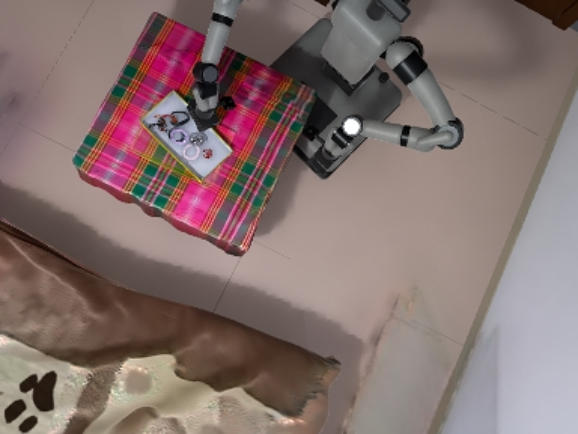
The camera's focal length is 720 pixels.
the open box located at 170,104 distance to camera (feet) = 7.9
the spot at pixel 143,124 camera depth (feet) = 7.8
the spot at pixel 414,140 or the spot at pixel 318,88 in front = spot at pixel 414,140
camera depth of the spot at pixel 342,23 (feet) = 7.0
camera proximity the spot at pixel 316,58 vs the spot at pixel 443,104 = spot at pixel 443,104
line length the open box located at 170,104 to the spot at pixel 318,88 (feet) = 2.3
